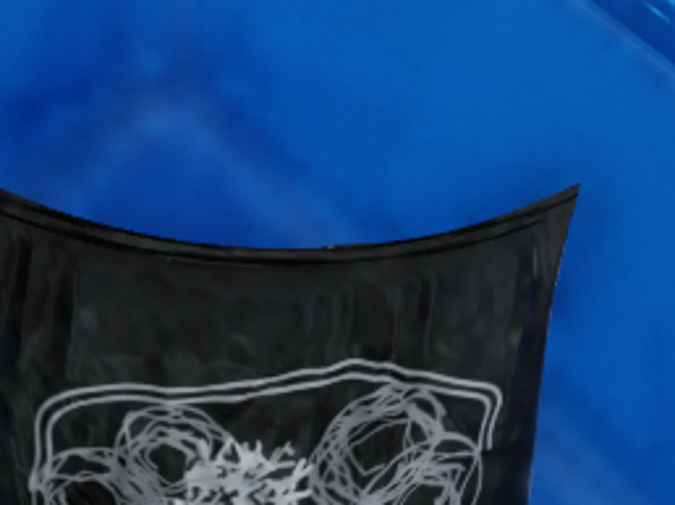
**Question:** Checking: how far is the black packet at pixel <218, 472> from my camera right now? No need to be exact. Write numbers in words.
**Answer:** Sixteen centimetres.

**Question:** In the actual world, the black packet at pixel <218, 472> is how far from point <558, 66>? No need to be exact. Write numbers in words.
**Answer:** Eight centimetres.

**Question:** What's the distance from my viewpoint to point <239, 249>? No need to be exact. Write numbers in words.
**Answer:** Seventeen centimetres.

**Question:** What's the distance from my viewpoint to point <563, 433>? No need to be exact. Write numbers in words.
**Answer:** Twenty-two centimetres.

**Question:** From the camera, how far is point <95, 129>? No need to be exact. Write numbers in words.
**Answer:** Twenty-four centimetres.

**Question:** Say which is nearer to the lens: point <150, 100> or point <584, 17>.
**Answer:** Point <584, 17>.

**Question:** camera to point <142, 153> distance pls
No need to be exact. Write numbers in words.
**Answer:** Twenty-four centimetres.

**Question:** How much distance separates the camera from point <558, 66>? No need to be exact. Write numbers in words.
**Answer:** Nineteen centimetres.

